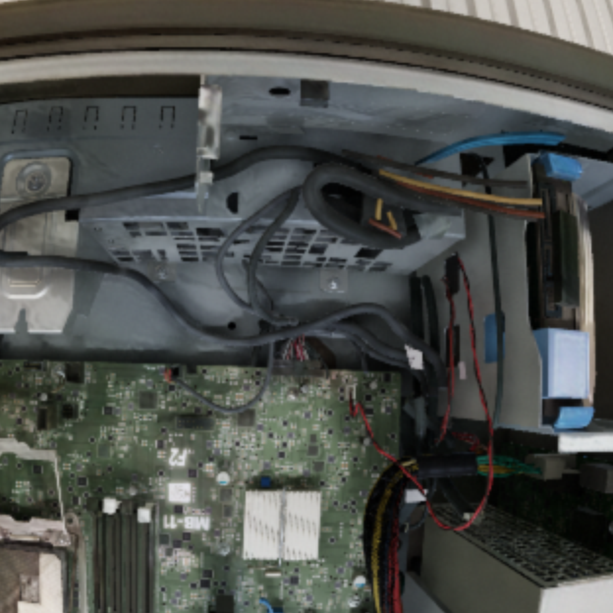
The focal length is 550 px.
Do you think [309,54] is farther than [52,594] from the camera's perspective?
No

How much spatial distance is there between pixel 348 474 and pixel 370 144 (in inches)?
7.32

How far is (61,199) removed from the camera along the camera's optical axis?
0.230 m

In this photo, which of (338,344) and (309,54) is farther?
(338,344)

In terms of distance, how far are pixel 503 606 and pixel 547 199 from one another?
6.72 inches

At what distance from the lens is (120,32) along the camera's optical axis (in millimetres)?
186

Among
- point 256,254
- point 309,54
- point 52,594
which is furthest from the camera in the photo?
point 52,594

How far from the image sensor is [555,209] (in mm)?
212

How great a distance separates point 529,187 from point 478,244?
53mm

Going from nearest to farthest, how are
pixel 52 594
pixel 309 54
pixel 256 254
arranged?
pixel 309 54, pixel 256 254, pixel 52 594

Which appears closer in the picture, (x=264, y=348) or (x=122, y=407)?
(x=122, y=407)

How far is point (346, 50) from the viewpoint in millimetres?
193

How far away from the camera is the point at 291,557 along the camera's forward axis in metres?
0.295

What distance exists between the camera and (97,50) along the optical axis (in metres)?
0.182

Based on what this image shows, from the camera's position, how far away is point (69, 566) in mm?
285

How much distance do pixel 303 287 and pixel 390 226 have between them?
116mm

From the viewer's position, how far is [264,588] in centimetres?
29.9

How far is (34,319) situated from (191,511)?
5.81 inches

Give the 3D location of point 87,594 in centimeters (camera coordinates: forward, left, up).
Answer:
(28.3, 13.1, -17.3)

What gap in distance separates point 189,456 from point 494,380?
176 millimetres

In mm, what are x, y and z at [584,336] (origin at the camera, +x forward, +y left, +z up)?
(201, -110, -9)

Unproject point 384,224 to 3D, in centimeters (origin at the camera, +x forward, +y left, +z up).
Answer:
(23.2, -3.3, 3.5)

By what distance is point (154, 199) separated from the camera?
9.64 inches
